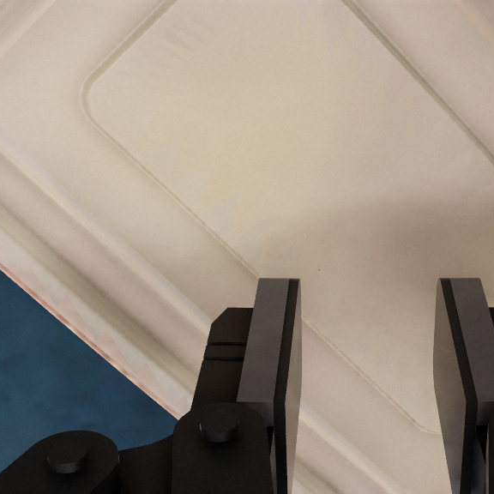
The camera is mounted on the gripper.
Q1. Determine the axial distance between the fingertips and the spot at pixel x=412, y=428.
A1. 4.2 cm.

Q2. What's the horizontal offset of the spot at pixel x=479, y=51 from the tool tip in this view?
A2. 2.1 cm right.

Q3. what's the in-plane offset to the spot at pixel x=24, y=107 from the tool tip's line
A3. 6.5 cm left, 2.6 cm up.

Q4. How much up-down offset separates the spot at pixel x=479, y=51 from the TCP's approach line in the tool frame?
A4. 3.7 cm up.

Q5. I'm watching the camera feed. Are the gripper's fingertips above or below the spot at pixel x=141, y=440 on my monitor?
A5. Above.

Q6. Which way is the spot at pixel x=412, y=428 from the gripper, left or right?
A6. Right.

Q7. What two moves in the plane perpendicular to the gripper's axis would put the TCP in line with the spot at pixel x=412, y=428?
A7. 1.1 cm right, 4.9 cm down.

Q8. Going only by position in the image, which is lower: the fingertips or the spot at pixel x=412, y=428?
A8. The spot at pixel x=412, y=428.

